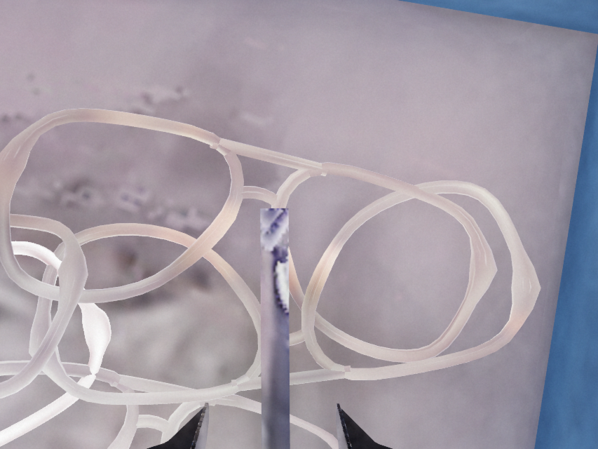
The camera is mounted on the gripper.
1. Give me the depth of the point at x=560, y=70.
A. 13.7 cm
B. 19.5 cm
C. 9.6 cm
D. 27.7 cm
D. 27.7 cm
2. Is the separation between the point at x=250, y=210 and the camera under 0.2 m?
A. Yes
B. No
B. No
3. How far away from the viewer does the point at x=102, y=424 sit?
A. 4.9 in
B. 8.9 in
B. 8.9 in
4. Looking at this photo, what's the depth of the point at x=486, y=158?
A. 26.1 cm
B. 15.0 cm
A. 26.1 cm
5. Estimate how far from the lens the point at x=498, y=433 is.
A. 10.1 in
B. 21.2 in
A. 10.1 in
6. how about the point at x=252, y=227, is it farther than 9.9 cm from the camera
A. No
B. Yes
B. Yes
